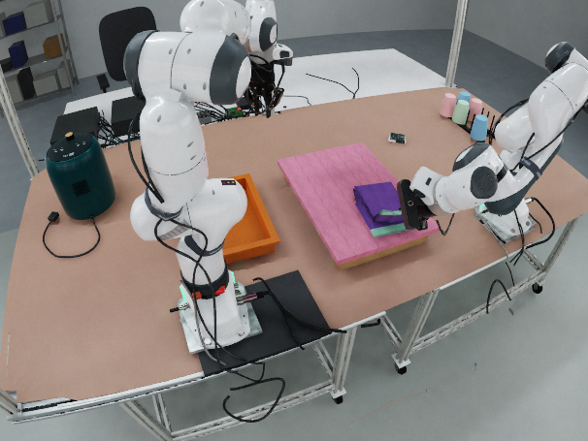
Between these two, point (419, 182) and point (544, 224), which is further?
point (544, 224)

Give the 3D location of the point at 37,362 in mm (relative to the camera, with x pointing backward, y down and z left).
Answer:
(-872, 409, 717)

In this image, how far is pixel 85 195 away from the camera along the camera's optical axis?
1219 millimetres

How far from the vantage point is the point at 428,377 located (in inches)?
63.36

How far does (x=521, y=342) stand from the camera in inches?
66.65

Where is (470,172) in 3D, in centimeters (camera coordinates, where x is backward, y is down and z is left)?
(-73.2, -9.6, -36.1)

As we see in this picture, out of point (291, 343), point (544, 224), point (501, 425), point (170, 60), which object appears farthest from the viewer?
point (501, 425)

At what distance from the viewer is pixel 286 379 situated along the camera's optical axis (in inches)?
64.25

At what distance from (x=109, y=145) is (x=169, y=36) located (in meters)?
1.31

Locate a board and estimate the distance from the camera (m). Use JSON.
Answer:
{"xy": [316, 174], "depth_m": 1.354}

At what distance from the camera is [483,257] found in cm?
116.2

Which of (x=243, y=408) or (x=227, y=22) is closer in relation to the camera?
(x=227, y=22)

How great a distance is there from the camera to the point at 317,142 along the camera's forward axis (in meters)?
1.65

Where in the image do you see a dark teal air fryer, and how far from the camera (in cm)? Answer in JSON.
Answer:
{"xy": [80, 176], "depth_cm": 116.8}

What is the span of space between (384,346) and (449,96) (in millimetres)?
1277

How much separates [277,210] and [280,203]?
42 millimetres

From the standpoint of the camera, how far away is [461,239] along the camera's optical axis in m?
1.22

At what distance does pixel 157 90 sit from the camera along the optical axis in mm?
559

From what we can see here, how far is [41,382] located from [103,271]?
0.41m
